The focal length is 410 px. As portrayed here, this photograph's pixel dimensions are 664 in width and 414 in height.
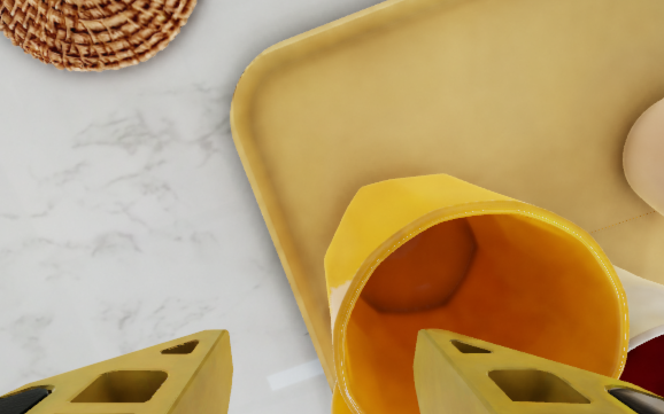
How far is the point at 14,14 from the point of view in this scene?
0.180 m

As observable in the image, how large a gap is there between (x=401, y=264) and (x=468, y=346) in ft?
0.413

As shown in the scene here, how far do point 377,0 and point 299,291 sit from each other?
14.1 cm

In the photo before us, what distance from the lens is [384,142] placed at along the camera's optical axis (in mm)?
200

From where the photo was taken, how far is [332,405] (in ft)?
0.604

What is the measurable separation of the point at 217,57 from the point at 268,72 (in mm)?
26

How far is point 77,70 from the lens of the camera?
0.614 ft

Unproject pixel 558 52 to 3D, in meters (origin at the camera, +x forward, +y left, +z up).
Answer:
(0.197, -0.104, 0.071)

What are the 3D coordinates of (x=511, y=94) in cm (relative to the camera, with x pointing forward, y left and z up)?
(20.0, -8.4, 5.3)

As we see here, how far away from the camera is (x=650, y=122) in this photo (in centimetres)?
18.5

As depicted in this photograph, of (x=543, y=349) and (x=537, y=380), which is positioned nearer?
(x=537, y=380)

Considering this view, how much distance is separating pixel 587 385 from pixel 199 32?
195mm

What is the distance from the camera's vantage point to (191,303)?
21.5 centimetres

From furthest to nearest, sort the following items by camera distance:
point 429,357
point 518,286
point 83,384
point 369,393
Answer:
point 518,286 > point 369,393 > point 429,357 > point 83,384

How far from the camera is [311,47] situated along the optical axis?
0.616 feet

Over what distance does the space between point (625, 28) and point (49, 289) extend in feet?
1.010

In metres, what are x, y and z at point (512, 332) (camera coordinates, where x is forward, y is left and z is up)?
(0.163, -0.070, -0.049)

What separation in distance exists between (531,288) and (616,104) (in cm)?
10.8

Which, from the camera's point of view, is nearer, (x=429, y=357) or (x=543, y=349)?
(x=429, y=357)

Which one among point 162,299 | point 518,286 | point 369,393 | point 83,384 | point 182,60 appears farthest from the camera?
point 162,299

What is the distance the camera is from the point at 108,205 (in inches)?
8.02

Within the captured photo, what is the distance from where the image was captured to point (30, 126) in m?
0.195
